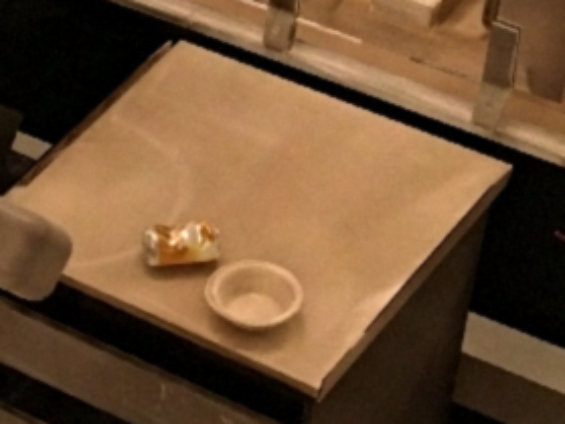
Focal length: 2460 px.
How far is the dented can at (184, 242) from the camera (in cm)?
378.7
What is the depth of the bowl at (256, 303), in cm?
362.8
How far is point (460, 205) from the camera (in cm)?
383.4
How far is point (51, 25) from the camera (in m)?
4.484
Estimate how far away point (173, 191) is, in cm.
385.5
